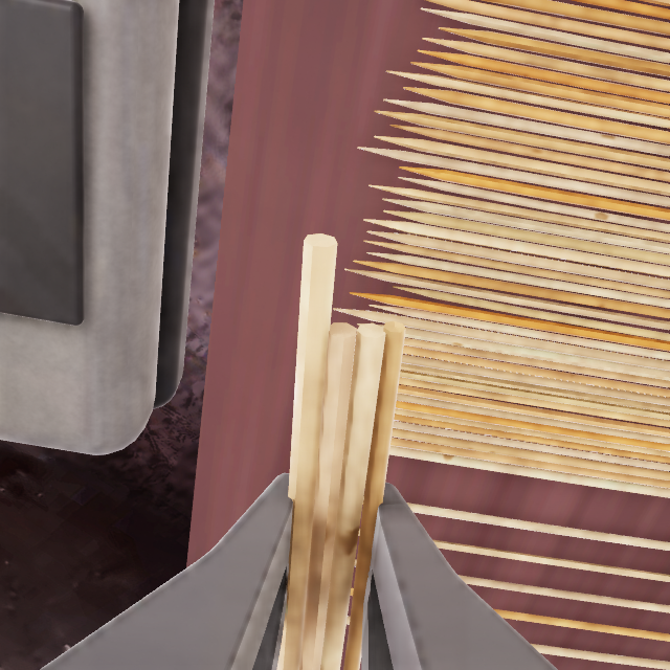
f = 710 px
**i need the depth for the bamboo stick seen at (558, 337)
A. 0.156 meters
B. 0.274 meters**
B

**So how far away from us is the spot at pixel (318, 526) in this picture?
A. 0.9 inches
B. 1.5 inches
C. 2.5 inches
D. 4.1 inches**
D

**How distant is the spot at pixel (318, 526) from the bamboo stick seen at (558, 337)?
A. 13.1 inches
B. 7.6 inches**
B

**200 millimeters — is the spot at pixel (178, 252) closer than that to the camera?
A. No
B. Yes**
A

